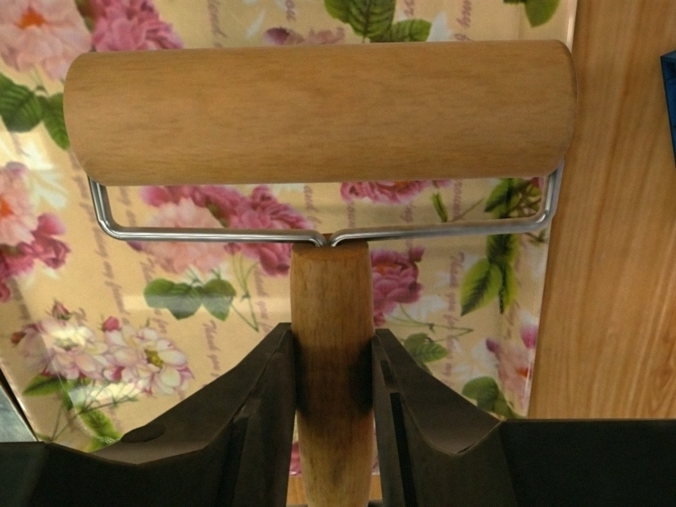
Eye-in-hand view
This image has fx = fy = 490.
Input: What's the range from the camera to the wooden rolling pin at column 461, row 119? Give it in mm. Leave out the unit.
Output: 99
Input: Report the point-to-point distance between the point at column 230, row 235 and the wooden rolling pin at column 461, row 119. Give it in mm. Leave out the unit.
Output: 63
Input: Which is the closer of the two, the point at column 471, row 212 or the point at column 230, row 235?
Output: point at column 230, row 235
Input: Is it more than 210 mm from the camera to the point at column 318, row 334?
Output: no
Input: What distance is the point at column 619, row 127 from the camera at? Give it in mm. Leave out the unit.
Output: 162
